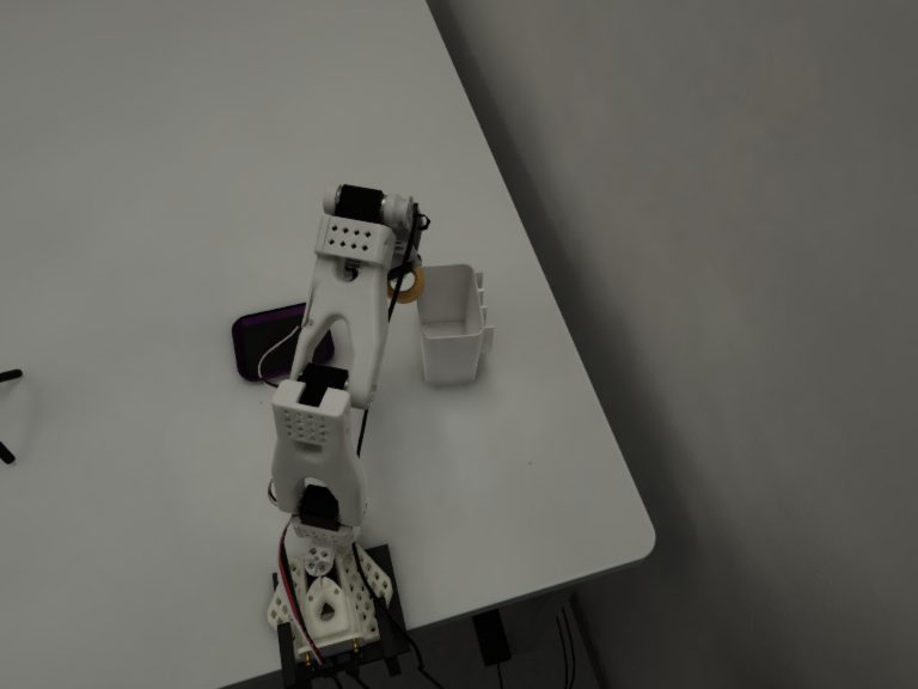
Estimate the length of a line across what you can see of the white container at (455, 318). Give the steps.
True size ≈ 13.0 cm
Opposite edges: (449, 263), (463, 382)
Size in pixels = √((463 - 449)² + (382 - 263)²) = 120 px
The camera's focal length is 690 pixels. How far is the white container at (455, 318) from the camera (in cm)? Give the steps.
Depth = focal length × true size / size in pixels = 690 × 13.0 / 120 = 74.8 cm
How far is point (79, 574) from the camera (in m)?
0.634
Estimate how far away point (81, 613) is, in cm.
61.6
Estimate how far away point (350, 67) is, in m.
1.061
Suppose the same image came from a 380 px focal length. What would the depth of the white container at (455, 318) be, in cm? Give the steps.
Depth = focal length × true size / size in pixels = 380 × 13.0 / 120 = 41.2 cm
